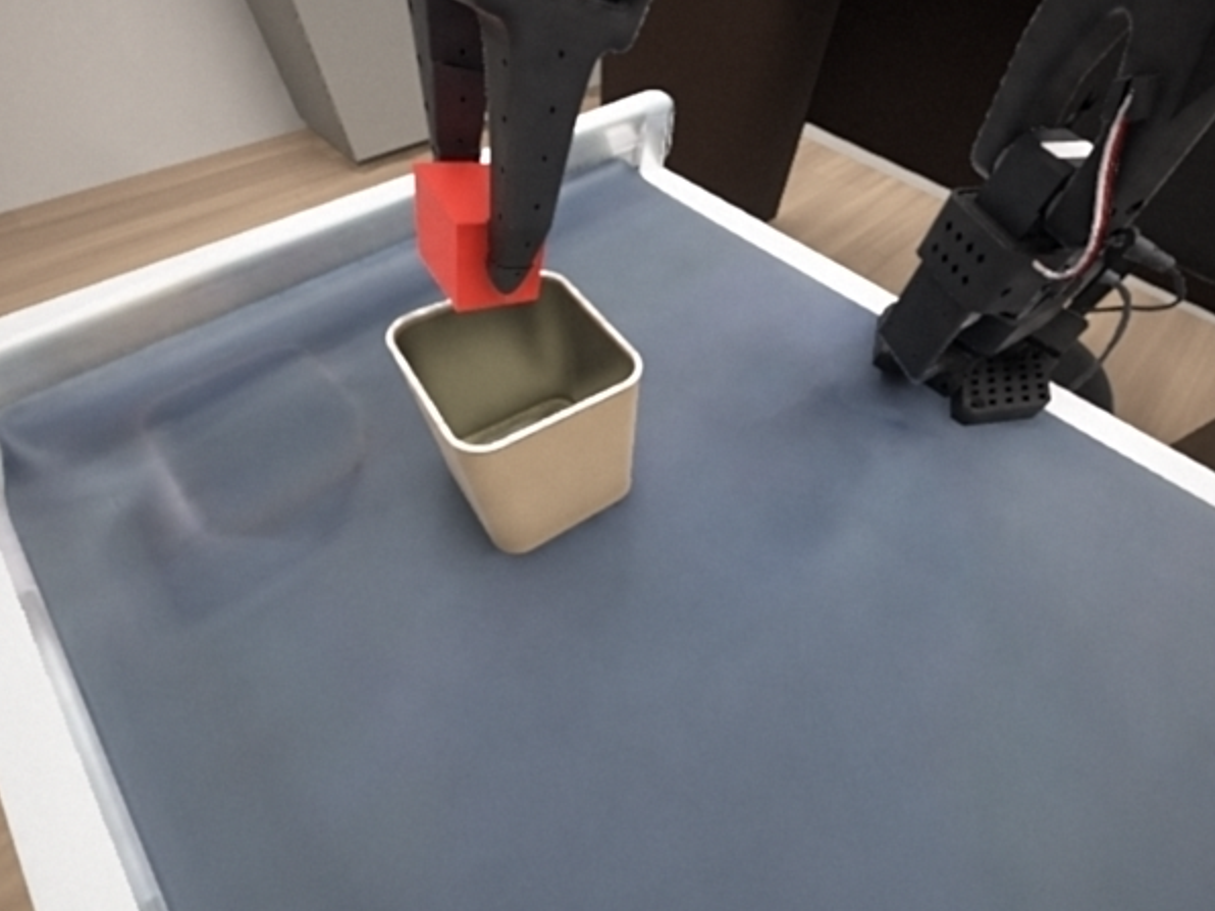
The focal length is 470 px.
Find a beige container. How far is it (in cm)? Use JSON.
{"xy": [555, 373], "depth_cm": 24.3}
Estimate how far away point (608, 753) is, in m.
0.177
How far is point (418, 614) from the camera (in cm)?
19.9
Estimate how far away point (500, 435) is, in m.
0.244
